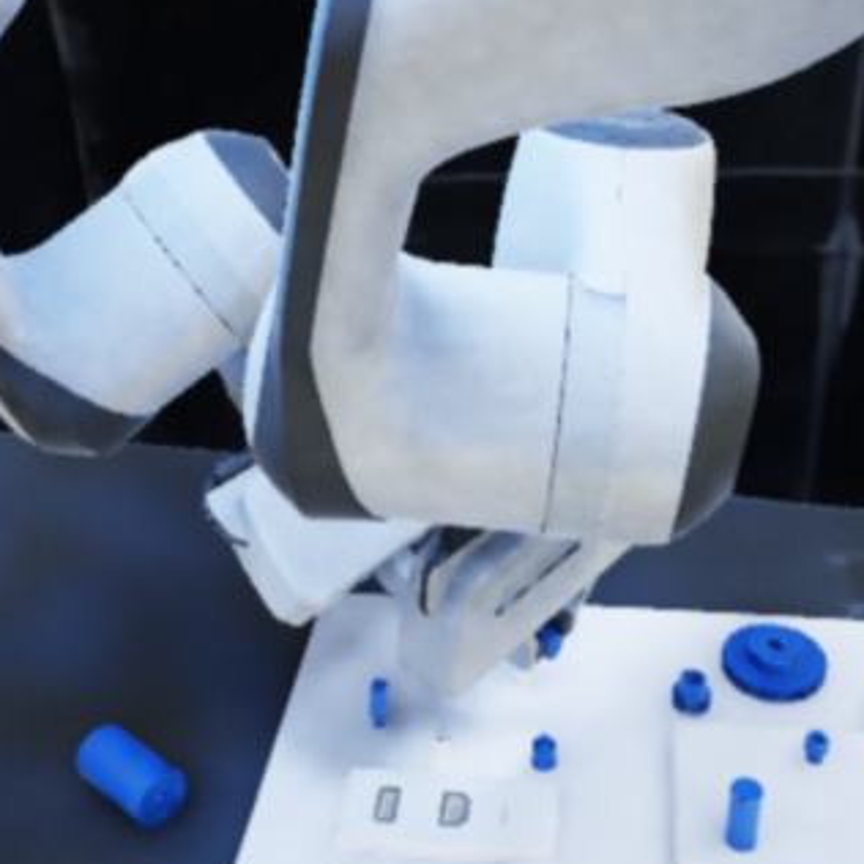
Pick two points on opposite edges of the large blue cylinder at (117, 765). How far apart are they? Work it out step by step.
Physical span ≈ 6.5 cm
Edges: (84, 741), (175, 809)
Apparent span = √((175 − 84)² + (809 − 741)²) = 114 px
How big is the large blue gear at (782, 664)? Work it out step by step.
Physical span ≈ 6.3 cm
Edges: (722, 664), (827, 664)
Apparent span = 827 − 722 = 105 px
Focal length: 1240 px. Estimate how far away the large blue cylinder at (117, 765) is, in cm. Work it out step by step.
Distance = focal length × physical span ÷ apparent span = 1240 × 6.5 ÷ 114 = 70.7 cm
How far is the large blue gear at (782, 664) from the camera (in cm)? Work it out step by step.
Distance = focal length × physical span ÷ apparent span = 1240 × 6.3 ÷ 105 = 74.4 cm
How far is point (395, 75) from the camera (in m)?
0.290
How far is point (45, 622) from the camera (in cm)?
84.1
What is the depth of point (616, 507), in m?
0.421
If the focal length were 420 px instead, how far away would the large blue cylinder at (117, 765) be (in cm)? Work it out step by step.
Distance = focal length × physical span ÷ apparent span = 420 × 6.5 ÷ 114 = 23.9 cm
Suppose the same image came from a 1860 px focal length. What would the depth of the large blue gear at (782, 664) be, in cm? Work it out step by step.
Distance = focal length × physical span ÷ apparent span = 1860 × 6.3 ÷ 105 = 111.6 cm
